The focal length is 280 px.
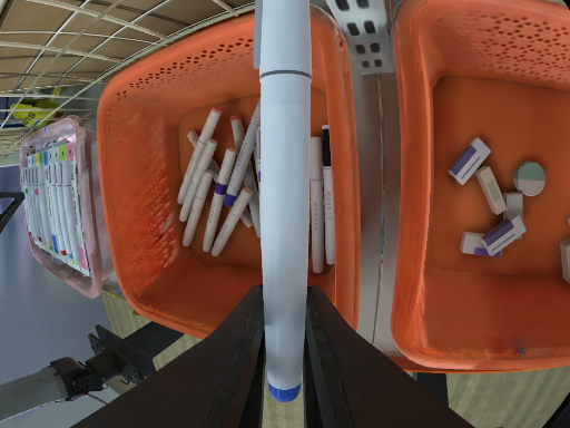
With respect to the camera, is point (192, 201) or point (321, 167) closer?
point (321, 167)

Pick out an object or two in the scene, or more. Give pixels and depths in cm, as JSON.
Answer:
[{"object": "white marker", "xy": [278, 194], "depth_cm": 6.8}, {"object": "eraser", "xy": [478, 152], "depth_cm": 18.5}]

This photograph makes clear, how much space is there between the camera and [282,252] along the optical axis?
0.234 feet

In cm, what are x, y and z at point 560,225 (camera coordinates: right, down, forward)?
(25.9, 1.1, 16.8)

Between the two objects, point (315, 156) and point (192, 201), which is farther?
point (192, 201)

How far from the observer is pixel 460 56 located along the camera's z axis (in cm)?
15.8

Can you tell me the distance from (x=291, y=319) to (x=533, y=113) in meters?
0.262

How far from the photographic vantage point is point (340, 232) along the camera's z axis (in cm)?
15.6

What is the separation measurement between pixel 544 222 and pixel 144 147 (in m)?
0.418

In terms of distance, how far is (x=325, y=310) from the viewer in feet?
0.234

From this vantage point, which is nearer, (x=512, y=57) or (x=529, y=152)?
(x=512, y=57)

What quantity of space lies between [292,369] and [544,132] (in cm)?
27.1

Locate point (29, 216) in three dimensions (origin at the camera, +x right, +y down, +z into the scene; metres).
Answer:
(-0.503, 0.005, 0.380)

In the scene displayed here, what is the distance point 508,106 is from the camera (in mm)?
172

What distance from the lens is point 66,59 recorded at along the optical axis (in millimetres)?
222

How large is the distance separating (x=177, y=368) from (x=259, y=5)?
0.294 ft

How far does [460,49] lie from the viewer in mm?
150

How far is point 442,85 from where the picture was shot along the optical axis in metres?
0.193
